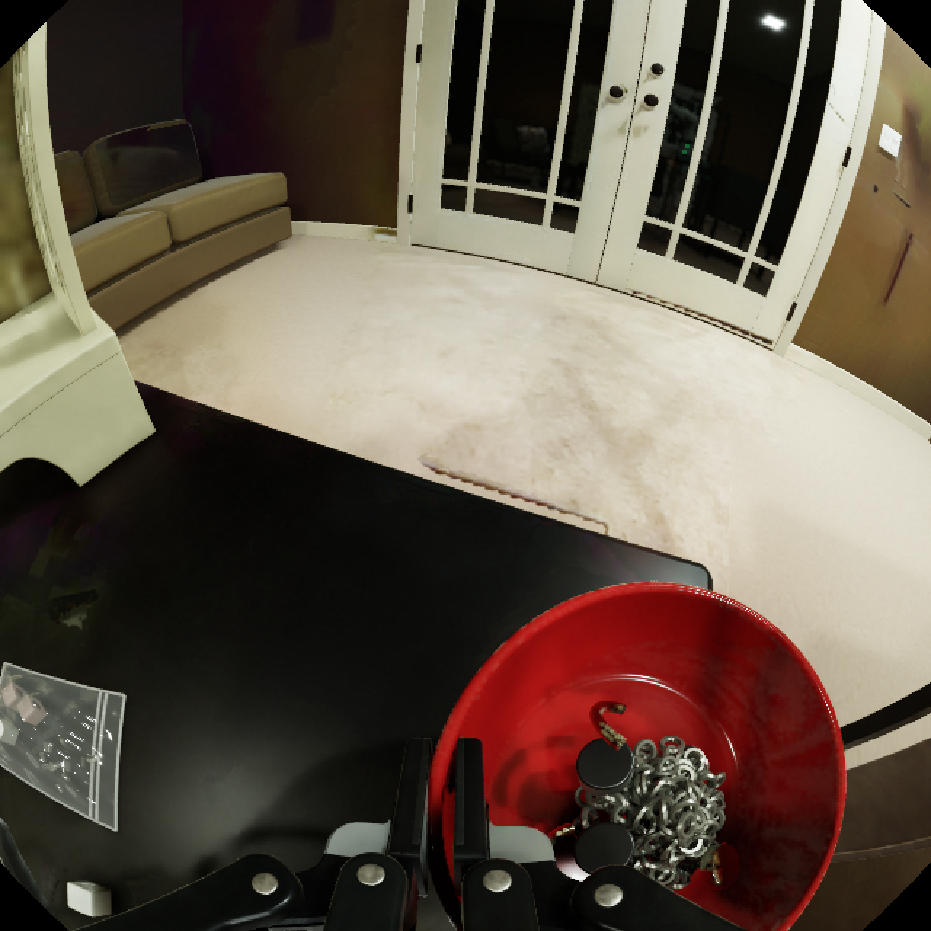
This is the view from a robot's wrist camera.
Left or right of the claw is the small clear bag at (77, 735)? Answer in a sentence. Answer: To line up with the small clear bag at (77, 735), the gripper must shift left.
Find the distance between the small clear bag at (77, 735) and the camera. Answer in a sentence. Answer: The range from the camera to the small clear bag at (77, 735) is 110 mm.
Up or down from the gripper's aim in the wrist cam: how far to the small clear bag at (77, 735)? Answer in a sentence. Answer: The TCP, moving up or down in the tool frame to center on the small clear bag at (77, 735), needs to go 56 mm down.
